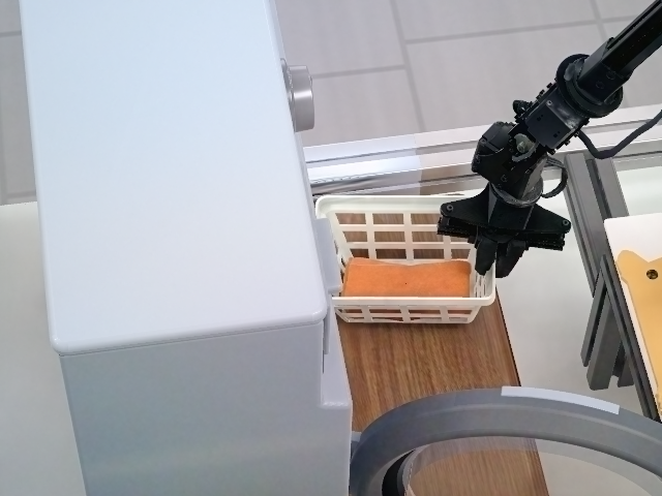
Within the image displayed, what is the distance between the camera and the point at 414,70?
282.5 cm

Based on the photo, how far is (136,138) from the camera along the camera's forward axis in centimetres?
103.6

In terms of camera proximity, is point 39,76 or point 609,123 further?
point 609,123

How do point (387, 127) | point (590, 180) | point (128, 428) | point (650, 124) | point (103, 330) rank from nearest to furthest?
point (103, 330) → point (128, 428) → point (650, 124) → point (590, 180) → point (387, 127)

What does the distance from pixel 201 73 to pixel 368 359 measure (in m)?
0.50

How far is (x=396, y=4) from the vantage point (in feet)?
9.52

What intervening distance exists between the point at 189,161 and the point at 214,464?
0.593 ft

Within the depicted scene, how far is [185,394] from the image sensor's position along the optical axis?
1.01 metres

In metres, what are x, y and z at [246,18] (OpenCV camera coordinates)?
(-0.048, -0.132, 1.087)

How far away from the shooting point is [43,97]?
1051mm

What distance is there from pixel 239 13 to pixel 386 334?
0.50 m

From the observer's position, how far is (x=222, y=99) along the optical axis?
105.2cm

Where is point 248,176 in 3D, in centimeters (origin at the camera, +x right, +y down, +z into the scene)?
(-4.4, -3.9, 102.2)

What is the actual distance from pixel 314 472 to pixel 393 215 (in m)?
0.52

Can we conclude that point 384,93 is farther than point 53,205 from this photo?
Yes

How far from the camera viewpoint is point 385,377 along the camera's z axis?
59.39 inches

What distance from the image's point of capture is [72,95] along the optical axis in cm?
105.2
